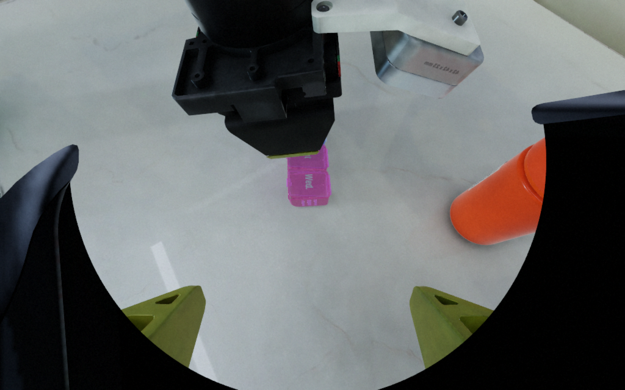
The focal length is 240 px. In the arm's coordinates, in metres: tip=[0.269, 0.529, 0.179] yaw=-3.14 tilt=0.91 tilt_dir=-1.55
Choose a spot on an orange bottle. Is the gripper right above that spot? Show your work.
Orange bottle: at (502, 193)
Spot straight below the gripper: (313, 291)
Offset right in the picture ≈ 0.130 m
Offset up in the picture ≈ 0.061 m
Picture right, in the arm's axes = (cos(yaw), sin(yaw)) = (cos(-3.14), sin(-3.14)) = (-1.000, -0.002)
Picture up, in the arm's axes = (-sin(yaw), cos(yaw)) = (0.002, -1.000)
Move = offset right · picture right + offset up · picture up = 0.130 · (-1.000, -0.002) + 0.061 · (0.002, -1.000) = (-0.130, -0.061) m
New position = tip + move = (0.269, 0.529) + (-0.130, -0.061) = (0.139, 0.468) m
Length of the move = √((-0.130)² + (-0.061)²) = 0.144 m
Lined up (within 0.02 m)? 0.144 ≥ 0.02, so no
